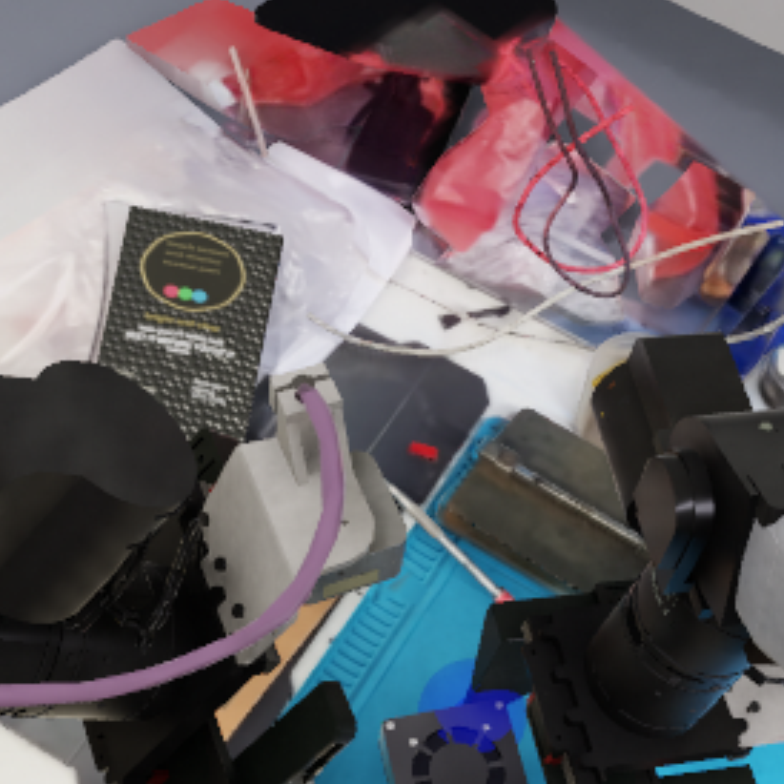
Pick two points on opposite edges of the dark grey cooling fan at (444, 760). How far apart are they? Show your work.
Real span ≈ 6.4 cm
Edge pixels: (386, 773), (517, 744)
Span in pixels = √((517 - 386)² + (773 - 744)²) = 134 px
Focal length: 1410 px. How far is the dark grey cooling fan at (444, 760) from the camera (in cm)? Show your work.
Depth = focal length × real span / span in pixels = 1410 × 6.4 / 134 = 67.3 cm
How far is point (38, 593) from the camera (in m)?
0.415
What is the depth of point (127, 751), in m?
0.509
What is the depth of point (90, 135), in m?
0.918
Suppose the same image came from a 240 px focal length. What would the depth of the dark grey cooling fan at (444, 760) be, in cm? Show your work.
Depth = focal length × real span / span in pixels = 240 × 6.4 / 134 = 11.5 cm
